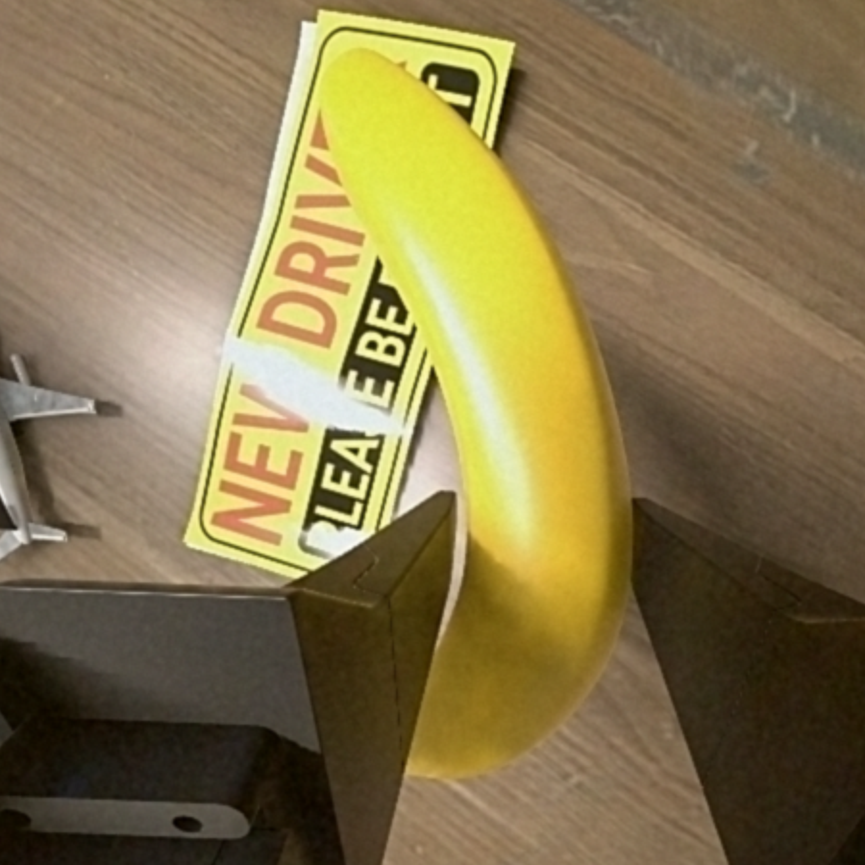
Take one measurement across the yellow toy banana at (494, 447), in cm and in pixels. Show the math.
Physical span: about 12.3 cm
Endpoints: (451, 106), (532, 749)
Span in pixels = sqrt((532 - 451)^2 + (749 - 106)^2) = 648 px
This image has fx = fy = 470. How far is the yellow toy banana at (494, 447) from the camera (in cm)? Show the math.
Distance from the camera = focal length * physical span / span in pixels = 470 * 12.3 / 648 = 8.9 cm
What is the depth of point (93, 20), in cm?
24.3
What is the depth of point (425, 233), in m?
0.085
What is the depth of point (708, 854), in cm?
23.5
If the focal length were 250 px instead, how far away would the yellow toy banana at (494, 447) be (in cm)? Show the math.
Distance from the camera = focal length * physical span / span in pixels = 250 * 12.3 / 648 = 4.7 cm
